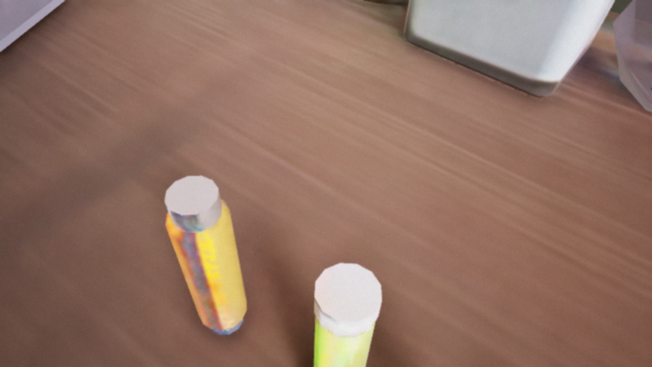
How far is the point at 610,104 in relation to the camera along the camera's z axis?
23.9 centimetres

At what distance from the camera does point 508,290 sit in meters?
0.161

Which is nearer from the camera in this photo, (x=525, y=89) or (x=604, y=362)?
(x=604, y=362)

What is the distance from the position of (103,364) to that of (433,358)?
0.338 feet

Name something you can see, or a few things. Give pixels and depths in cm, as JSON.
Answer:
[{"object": "orange-yellow spool", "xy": [205, 223], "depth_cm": 10.2}, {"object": "yellow-green spool", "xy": [354, 291], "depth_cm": 9.0}]

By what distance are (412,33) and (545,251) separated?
15.0cm

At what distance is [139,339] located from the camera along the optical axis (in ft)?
0.471

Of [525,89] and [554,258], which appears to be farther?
[525,89]

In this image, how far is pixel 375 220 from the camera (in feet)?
0.590

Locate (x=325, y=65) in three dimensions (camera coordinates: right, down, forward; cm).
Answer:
(0.0, -6.6, 25.2)

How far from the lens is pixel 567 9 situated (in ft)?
0.669

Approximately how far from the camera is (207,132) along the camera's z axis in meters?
0.210

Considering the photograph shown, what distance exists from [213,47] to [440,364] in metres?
0.206

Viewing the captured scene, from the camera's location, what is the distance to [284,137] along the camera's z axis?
0.691 ft

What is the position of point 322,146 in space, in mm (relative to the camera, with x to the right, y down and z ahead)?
(-2, -17, 207)

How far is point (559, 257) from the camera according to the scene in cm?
17.2

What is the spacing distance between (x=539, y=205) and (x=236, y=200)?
127 mm

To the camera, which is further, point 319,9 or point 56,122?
point 319,9
